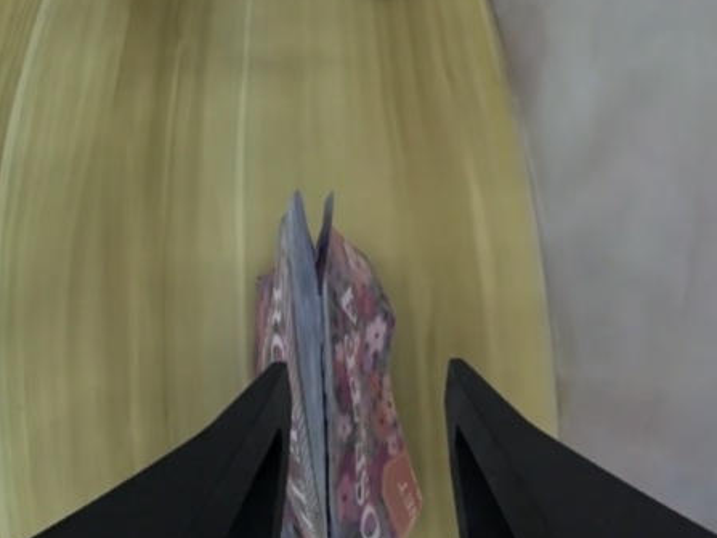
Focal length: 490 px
Seen from the camera, point (95, 201) lies at a depth of 27.3 centimetres.
The arm's lateral step to align the jaws with point (344, 286) is 0.8 centimetres to the left.
Seen from the gripper's frame, the fingertips reach point (398, 448) by moving 1.6 centimetres to the right, 11.4 centimetres down and 6.9 centimetres forward.
Seen from the wrist camera, point (95, 201) is offset from the fingertips by 16.4 centimetres to the left.
The approach depth from the fingertips to point (344, 286) is about 7.4 centimetres.
